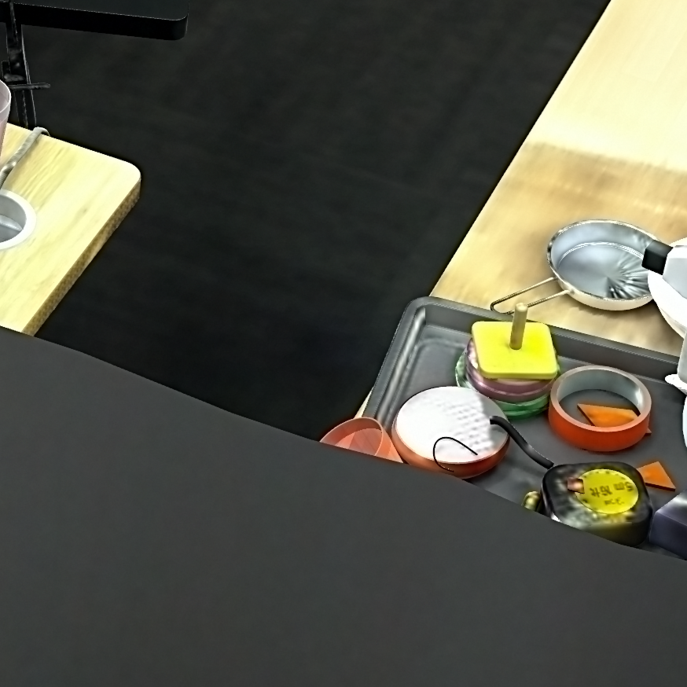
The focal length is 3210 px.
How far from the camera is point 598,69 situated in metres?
3.299

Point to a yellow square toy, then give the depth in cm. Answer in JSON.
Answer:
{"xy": [512, 345], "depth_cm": 285.9}

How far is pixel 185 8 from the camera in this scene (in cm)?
330.0

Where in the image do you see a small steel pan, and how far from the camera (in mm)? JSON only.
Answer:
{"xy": [599, 265], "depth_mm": 3053}

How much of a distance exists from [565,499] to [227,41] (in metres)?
1.881

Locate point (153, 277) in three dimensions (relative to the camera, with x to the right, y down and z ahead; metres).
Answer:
(-0.243, -0.084, 4.102)

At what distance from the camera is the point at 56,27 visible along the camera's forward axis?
3292mm

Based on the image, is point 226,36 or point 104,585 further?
point 226,36

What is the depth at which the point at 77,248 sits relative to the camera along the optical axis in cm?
287.1

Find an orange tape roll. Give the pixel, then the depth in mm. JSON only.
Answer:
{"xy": [599, 374], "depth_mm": 2900}

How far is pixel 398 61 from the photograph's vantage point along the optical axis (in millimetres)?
4512

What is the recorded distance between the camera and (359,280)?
4137 millimetres

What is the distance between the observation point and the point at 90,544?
1310mm

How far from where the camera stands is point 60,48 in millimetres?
4460

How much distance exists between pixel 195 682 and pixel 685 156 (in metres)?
1.940

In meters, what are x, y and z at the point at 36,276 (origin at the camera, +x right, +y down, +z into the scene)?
(-0.271, -0.059, 2.836)

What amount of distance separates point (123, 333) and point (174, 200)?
28.2 cm

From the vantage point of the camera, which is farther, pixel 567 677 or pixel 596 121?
pixel 596 121

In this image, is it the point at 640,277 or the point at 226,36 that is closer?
the point at 640,277

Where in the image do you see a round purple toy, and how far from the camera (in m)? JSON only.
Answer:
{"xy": [492, 387], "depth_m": 2.849}

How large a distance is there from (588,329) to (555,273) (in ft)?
0.210

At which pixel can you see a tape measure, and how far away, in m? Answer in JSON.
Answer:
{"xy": [599, 486], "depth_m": 2.765}
